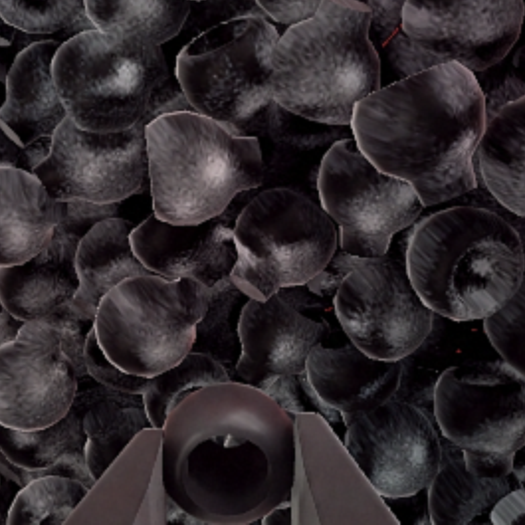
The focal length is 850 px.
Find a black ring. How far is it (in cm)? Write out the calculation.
Location: (270, 450)
Edges: (162, 453), (295, 453)
Size in the image = 295 − 162 = 133 px
Real size ≈ 1.6 cm
Distance = focal length × real size / size in the image = 850 × 1.6 / 133 = 10.2 cm
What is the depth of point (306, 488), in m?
0.09
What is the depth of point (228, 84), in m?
0.13
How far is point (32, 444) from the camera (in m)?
0.17
